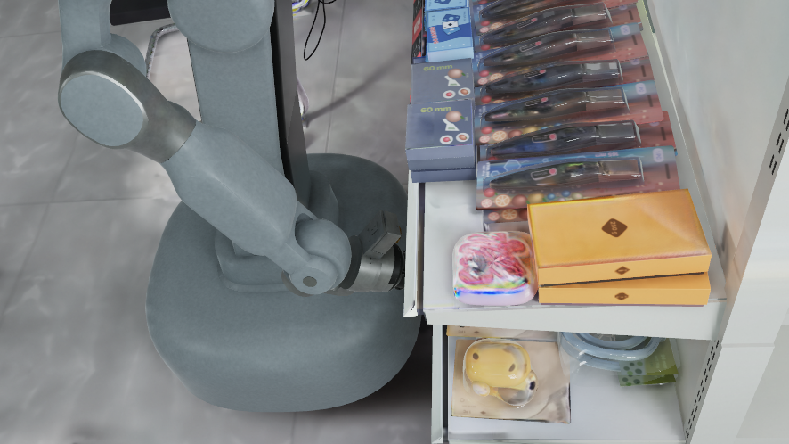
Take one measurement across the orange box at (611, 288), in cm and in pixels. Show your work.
Actual span: about 16.1 cm
Edges: (538, 288), (710, 288)
Span in pixels = 710 - 538 = 172 px
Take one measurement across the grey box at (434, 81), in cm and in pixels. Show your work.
Actual span: about 8.2 cm
Edges: (410, 81), (473, 83)
Span in pixels = sqrt((473 - 410)^2 + (83 - 81)^2) = 63 px
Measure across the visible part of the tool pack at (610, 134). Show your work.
Actual span: about 18.2 cm
Edges: (509, 138), (673, 133)
Span in pixels = sqrt((673 - 509)^2 + (138 - 133)^2) = 164 px
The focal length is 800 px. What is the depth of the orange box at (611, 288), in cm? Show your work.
Depth = focal length * actual span / span in pixels = 800 * 16.1 / 172 = 74.9 cm
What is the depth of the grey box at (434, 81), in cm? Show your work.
Depth = focal length * actual span / span in pixels = 800 * 8.2 / 63 = 104.1 cm
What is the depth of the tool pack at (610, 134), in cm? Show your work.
Depth = focal length * actual span / span in pixels = 800 * 18.2 / 164 = 88.8 cm
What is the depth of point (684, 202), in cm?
81.4
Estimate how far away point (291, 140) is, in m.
1.37
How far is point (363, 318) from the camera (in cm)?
147.2
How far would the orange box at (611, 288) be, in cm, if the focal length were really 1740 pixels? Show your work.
Depth = focal length * actual span / span in pixels = 1740 * 16.1 / 172 = 162.9 cm
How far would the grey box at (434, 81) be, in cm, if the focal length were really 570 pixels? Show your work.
Depth = focal length * actual span / span in pixels = 570 * 8.2 / 63 = 74.2 cm
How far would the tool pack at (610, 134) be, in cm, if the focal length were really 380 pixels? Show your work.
Depth = focal length * actual span / span in pixels = 380 * 18.2 / 164 = 42.2 cm
